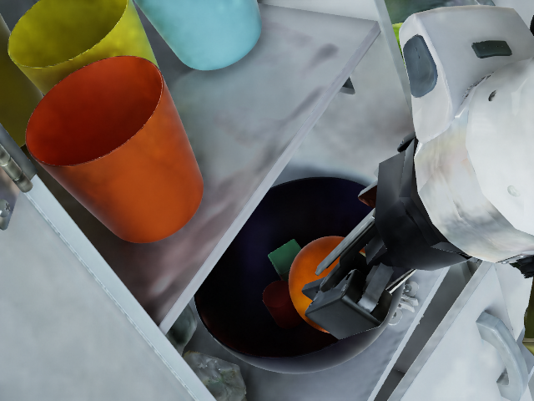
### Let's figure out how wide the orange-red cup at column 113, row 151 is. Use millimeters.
71 mm.

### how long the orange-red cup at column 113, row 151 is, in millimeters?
102 mm.

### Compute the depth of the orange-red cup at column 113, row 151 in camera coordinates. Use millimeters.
442 mm.

